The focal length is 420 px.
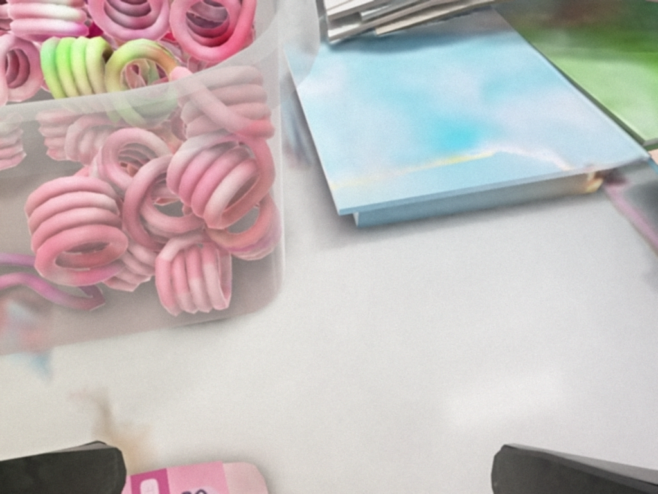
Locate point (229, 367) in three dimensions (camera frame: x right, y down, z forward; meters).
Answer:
(-0.048, 0.058, 0.203)

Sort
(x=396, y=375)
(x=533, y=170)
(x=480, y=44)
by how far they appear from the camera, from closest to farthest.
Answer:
1. (x=396, y=375)
2. (x=533, y=170)
3. (x=480, y=44)

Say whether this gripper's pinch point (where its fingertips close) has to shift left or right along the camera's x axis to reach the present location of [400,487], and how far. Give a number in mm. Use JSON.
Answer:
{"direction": "right", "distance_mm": 35}

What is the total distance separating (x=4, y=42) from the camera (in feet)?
0.696

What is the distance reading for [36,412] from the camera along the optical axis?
0.192m

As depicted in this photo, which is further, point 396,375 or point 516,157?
point 516,157

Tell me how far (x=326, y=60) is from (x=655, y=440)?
0.908 feet

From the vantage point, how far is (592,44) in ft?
1.000

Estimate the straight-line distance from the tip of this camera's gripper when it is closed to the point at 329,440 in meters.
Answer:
0.098

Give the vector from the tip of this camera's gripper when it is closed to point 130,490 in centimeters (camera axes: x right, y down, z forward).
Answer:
(-6.8, 4.7, 6.1)

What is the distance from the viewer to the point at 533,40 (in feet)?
1.012

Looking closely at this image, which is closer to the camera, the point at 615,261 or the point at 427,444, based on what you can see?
the point at 427,444

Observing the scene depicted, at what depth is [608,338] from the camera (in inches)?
8.16

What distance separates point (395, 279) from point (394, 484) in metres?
0.097

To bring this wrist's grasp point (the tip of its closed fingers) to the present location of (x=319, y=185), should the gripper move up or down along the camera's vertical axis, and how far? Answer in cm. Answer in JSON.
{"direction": "up", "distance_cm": 8.2}

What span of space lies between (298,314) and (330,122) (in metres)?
0.117

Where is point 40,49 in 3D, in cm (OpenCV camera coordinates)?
(-17.9, -12.3, 26.2)

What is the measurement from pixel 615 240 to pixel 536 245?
4.6cm

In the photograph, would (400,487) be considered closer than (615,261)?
Yes

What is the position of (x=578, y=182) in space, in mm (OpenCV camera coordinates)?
(146, -38, 247)

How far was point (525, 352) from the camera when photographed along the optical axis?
0.204 metres

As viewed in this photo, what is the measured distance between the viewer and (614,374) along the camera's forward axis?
198mm

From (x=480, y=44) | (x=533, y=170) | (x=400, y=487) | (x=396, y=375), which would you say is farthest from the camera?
(x=480, y=44)

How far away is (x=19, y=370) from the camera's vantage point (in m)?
0.203

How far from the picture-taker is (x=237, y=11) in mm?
200

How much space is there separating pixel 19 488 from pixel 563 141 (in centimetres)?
27.2

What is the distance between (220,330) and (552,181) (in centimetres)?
20.2
